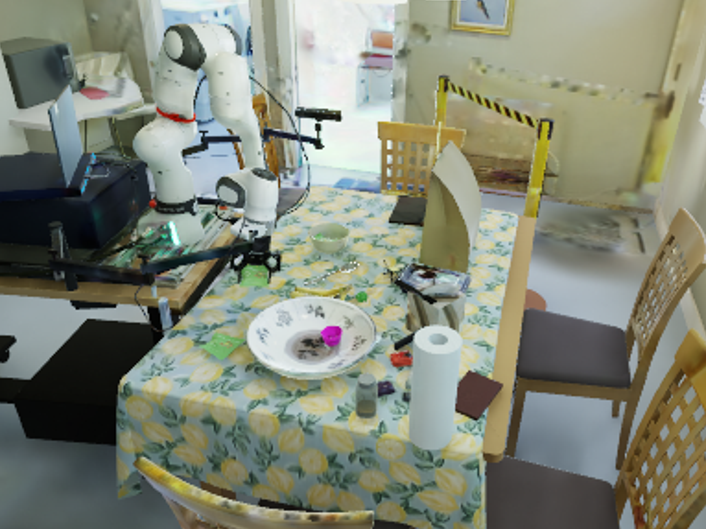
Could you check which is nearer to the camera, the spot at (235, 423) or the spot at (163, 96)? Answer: The spot at (235, 423).
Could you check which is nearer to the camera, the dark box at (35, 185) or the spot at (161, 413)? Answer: The spot at (161, 413).
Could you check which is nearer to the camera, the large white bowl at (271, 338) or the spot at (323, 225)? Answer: The large white bowl at (271, 338).
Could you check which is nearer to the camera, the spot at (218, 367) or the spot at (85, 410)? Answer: The spot at (218, 367).
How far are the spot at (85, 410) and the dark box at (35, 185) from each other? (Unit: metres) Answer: 0.78 metres.
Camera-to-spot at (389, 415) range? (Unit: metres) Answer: 1.44 metres.
